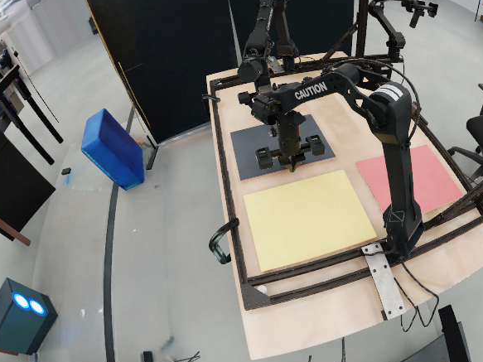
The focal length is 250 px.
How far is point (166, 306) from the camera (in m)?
1.301
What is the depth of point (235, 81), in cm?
106.6
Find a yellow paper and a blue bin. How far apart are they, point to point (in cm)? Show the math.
Yellow paper: pixel (311, 217), depth ≈ 63.4 cm
Blue bin: pixel (103, 146), depth ≈ 150.5 cm
Gap across the image ≈ 125.8 cm
Depth gap = 150.5 − 63.4 = 87.1 cm
Straight-line distance = √(gap across the image² + depth gap²) = √(125.8² + 87.1²) = 153.0 cm
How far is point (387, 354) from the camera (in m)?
0.972
